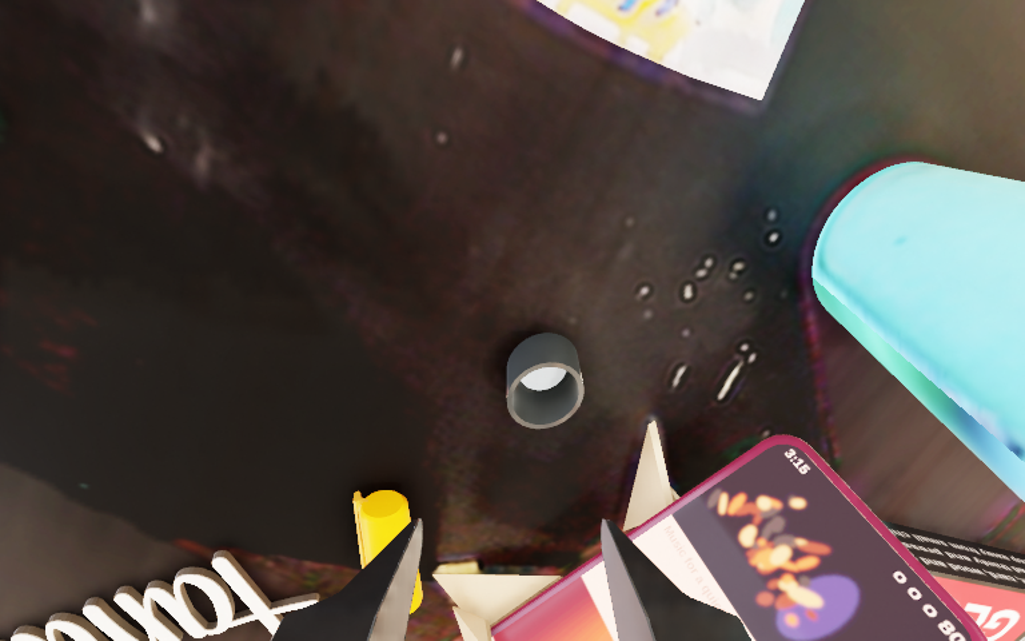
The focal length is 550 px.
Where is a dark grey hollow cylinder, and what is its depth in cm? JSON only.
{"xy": [531, 366], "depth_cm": 16.1}
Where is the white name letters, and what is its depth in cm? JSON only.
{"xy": [220, 596], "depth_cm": 19.3}
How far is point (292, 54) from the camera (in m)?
0.130
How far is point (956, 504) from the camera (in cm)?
26.1
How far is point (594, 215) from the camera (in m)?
0.163
